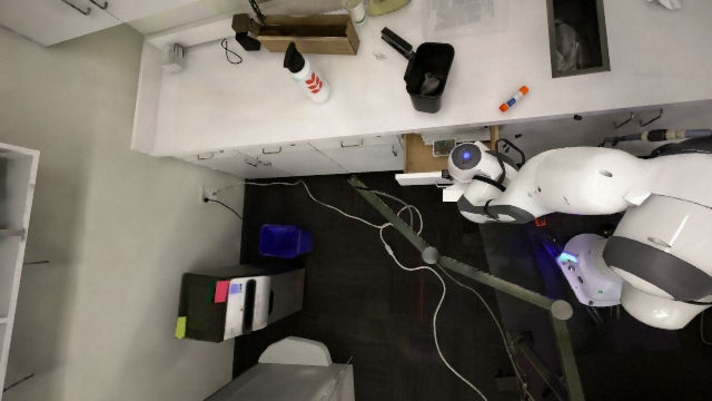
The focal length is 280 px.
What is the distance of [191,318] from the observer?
5.040 feet

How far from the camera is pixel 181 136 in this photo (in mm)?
1442

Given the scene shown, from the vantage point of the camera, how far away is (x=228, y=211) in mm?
2032

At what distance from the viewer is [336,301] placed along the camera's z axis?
1976mm

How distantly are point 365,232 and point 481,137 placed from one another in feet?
3.495

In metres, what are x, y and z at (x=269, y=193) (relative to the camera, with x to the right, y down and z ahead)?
(-0.702, -0.059, 2.254)

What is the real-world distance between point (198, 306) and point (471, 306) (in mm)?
1599

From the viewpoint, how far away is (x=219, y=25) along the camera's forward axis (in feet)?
4.441

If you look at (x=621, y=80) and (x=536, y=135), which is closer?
(x=621, y=80)

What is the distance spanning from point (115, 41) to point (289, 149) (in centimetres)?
97.1

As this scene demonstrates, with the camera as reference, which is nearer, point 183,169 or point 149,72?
point 149,72

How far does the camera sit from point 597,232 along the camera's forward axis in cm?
91.9

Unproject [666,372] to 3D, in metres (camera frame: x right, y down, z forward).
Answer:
(0.937, 0.518, 0.834)

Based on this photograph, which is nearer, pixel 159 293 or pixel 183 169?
pixel 159 293

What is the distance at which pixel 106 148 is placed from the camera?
4.254 feet

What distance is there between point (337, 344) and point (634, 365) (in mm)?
1546

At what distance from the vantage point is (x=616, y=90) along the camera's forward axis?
89.9cm
